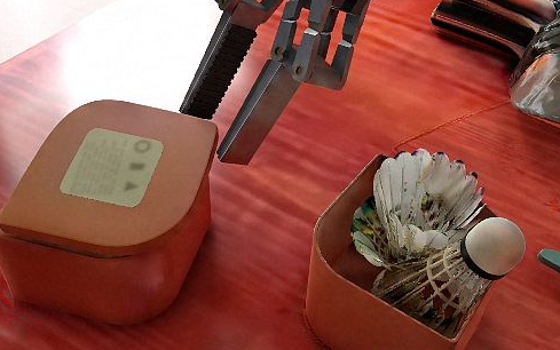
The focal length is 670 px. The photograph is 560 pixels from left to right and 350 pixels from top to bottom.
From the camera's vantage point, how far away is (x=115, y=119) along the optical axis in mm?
395

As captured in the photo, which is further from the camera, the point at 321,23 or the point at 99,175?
the point at 99,175

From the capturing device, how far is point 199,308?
40.2cm

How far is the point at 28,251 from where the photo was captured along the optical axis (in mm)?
359

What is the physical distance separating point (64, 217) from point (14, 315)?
0.086 m

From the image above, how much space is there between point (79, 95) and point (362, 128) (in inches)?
8.97

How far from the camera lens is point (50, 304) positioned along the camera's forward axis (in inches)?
15.50

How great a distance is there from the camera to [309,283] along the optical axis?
1.235 feet

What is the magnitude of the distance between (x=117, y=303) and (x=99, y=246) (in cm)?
5.1

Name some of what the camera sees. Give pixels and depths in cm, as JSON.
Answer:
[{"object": "white shuttlecocks", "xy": [433, 190], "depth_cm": 38.9}, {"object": "labelled lid", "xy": [102, 195], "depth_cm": 35.8}]

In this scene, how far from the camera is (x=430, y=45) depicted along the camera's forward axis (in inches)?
23.99

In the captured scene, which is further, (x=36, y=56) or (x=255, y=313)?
(x=36, y=56)

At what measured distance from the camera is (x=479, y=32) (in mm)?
600

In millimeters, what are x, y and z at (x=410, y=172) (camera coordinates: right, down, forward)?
(76, -2, 386)

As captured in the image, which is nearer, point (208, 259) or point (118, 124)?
point (118, 124)

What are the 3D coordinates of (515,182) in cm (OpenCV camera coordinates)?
(17.2, 0.5, 48.7)

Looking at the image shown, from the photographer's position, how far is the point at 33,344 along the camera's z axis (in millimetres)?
381

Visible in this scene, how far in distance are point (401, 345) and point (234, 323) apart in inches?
4.13
